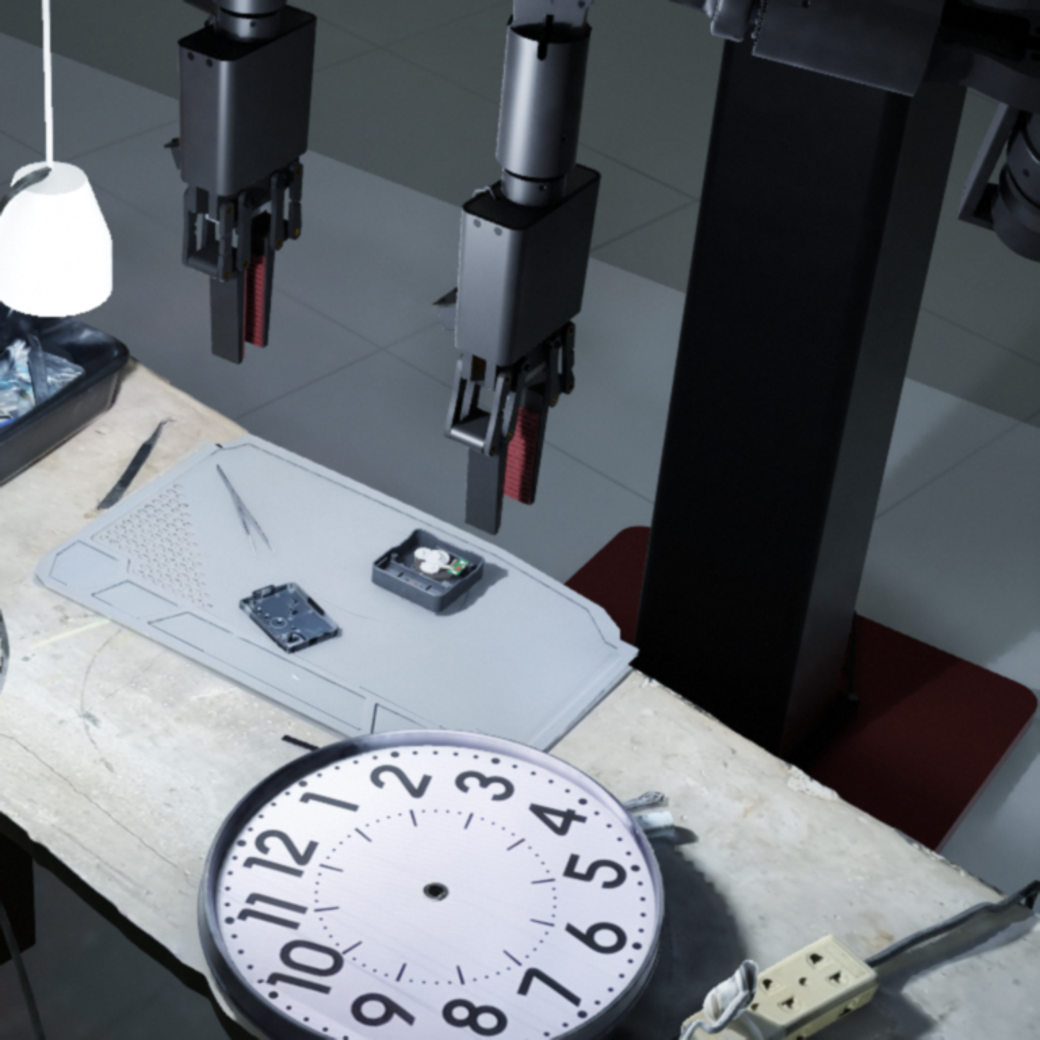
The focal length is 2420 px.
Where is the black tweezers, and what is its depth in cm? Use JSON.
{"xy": [146, 454], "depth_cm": 167.4}
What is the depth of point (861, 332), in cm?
193.3
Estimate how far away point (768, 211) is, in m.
1.911
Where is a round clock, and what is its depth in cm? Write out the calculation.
Pixel: (435, 909)
Edge pixels: (200, 884), (663, 884)
Size in the image = 663 - 200 = 463 px
Real size ≈ 25.4 cm
Distance = focal length · real size / size in the image = 2420 · 25.4 / 463 = 132.8 cm
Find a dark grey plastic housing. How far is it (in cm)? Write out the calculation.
Pixel: (401, 564)
Edge pixels: (387, 550), (468, 589)
Size in the image = √((468 - 387)² + (589 - 550)²) = 90 px
Real size ≈ 5.9 cm
Distance = focal length · real size / size in the image = 2420 · 5.9 / 90 = 158.6 cm
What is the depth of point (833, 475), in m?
2.014
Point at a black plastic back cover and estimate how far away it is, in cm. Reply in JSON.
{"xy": [287, 630], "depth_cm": 153.0}
